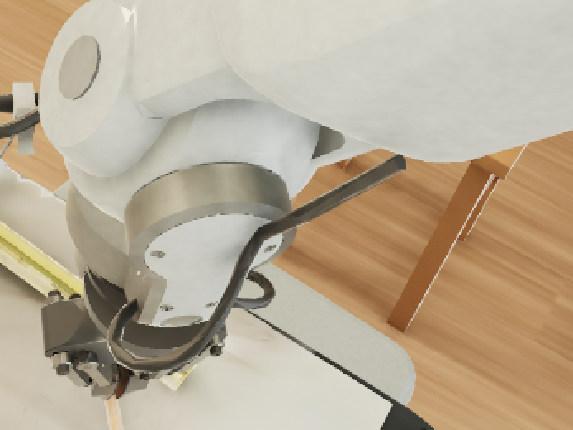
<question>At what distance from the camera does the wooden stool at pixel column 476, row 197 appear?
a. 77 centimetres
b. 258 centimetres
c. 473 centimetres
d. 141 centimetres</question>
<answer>d. 141 centimetres</answer>
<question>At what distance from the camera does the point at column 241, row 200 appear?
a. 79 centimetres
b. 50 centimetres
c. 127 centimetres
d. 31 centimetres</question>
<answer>d. 31 centimetres</answer>
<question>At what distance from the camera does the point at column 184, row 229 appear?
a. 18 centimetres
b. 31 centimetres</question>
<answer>b. 31 centimetres</answer>
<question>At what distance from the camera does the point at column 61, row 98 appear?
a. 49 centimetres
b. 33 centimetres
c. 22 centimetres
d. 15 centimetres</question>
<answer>b. 33 centimetres</answer>
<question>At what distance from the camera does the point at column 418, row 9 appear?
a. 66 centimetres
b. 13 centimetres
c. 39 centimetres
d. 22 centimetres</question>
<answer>d. 22 centimetres</answer>
